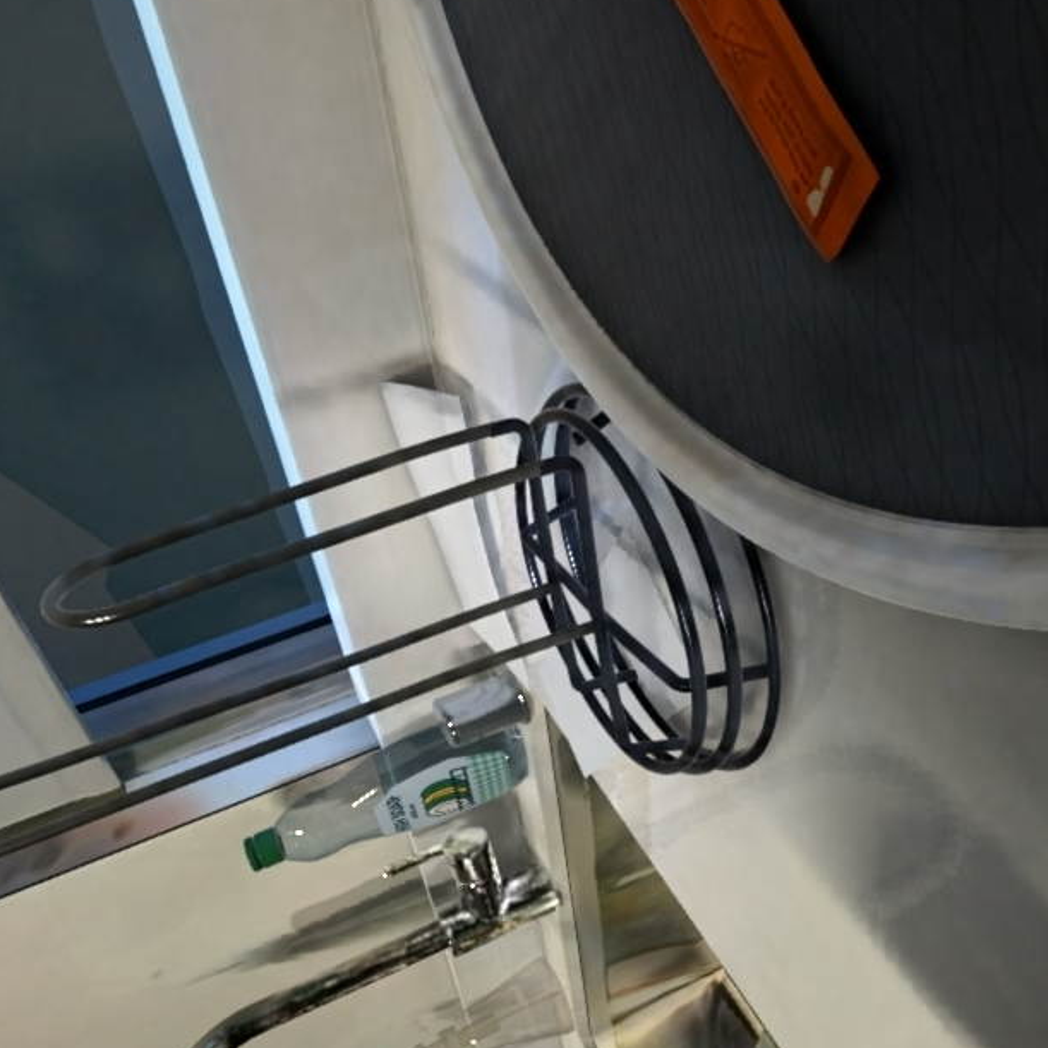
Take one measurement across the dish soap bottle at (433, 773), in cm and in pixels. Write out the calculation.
Physical size ~ 20.2 cm
Edge pixels: (276, 837), (523, 738)
Size in the image = sqrt((523 - 276)**2 + (837 - 738)**2) = 266 px
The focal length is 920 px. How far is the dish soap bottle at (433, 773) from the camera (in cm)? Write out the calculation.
Distance = focal length * physical size / size in the image = 920 * 20.2 / 266 = 69.9 cm
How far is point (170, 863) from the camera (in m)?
0.748
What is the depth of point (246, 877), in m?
0.794
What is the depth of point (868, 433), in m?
0.201
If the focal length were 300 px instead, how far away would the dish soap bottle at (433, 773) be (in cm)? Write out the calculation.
Distance = focal length * physical size / size in the image = 300 * 20.2 / 266 = 22.8 cm
